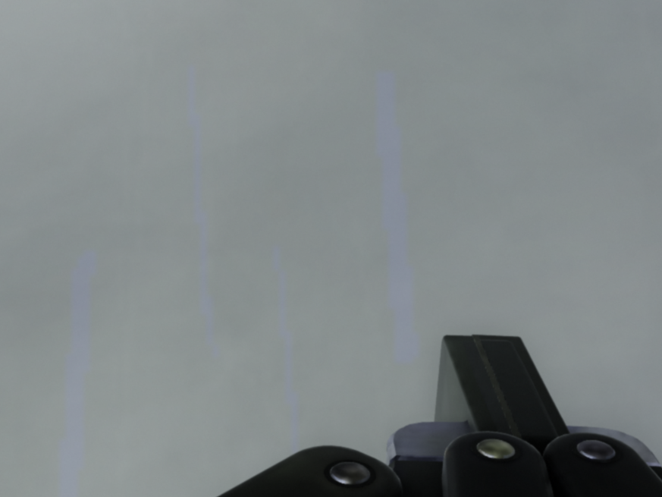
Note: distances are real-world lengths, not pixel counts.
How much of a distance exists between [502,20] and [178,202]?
3.74 inches

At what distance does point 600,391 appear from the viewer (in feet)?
0.74

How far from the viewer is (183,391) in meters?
0.22

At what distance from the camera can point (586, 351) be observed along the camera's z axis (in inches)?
8.99

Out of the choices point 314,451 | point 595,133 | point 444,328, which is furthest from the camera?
point 595,133

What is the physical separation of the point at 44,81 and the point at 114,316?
6.2cm

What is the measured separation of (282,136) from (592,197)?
7.3 cm

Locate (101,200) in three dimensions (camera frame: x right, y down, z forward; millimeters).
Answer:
(-51, -11, 235)

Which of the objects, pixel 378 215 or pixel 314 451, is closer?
pixel 314 451

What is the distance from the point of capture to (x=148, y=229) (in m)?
0.23

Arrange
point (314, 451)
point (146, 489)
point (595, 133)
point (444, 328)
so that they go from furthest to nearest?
point (595, 133) → point (444, 328) → point (146, 489) → point (314, 451)

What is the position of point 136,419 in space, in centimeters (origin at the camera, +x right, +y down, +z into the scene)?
(-4.0, 3.5, 21.3)

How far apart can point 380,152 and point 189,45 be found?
2.11 inches

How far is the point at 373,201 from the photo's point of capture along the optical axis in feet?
0.79

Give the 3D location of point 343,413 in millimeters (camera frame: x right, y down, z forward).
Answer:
(3, 34, 217)

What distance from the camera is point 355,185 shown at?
0.24m

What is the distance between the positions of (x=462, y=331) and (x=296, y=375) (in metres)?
0.04

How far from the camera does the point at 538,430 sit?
137 mm

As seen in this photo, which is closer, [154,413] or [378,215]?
[154,413]

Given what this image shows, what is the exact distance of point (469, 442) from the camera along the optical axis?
0.418 feet

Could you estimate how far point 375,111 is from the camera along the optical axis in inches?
9.89

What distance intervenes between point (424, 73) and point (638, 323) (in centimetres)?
7.8

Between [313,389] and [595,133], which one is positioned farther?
[595,133]
